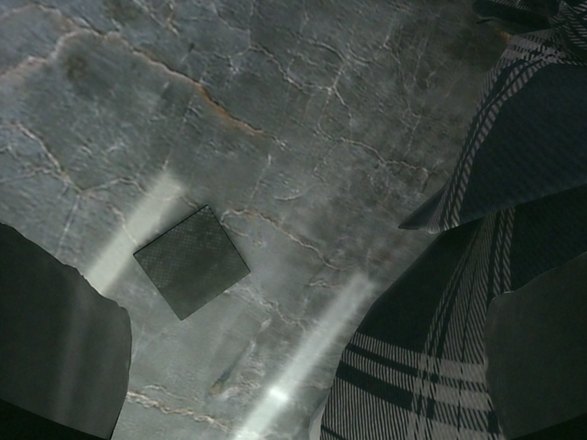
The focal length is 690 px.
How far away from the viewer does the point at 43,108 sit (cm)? Close to 24.9 centimetres.
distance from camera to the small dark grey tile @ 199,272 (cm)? The camera is 28.7 centimetres from the small dark grey tile @ 199,272.
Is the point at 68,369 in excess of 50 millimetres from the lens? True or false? True
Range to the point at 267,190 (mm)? Looks like 292 millimetres.
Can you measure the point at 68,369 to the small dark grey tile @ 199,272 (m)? Estimated: 0.206 metres.
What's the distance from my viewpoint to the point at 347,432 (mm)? Somewhere near 178 millimetres.
